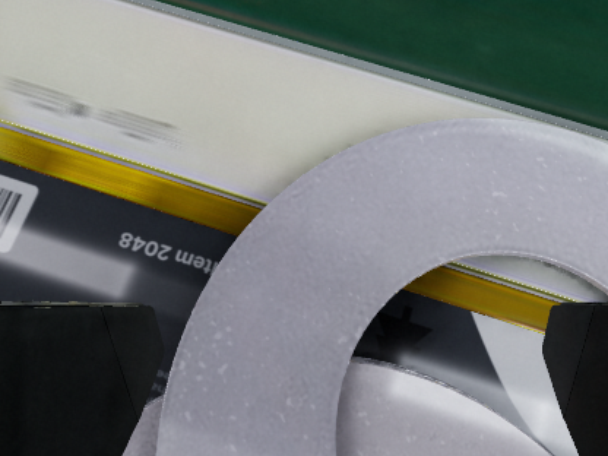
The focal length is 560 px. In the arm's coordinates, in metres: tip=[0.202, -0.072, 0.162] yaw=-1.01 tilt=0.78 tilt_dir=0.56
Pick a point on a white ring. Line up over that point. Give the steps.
White ring: at (310, 293)
Spot straight below the gripper: (360, 311)
Offset right in the image ~ -0.015 m
Offset up in the image ~ 0.005 m
Image right, in the arm's axes = (cos(yaw), sin(yaw)) = (cos(-1.01), sin(-1.01)) = (0.532, -0.847)
Image up, in the arm's axes = (-sin(yaw), cos(yaw)) = (0.847, 0.532)
Move = offset right * image right + offset up * image up = -0.015 * (0.532, -0.847) + 0.005 * (0.847, 0.532) = (-0.004, 0.015) m
New position = tip + move = (0.202, -0.072) + (-0.004, 0.015) = (0.198, -0.057) m
Length of the move = sqrt((-0.004)**2 + 0.015**2) = 0.016 m
Lined up before the move (within 0.02 m)? 0.016 < 0.02, so yes
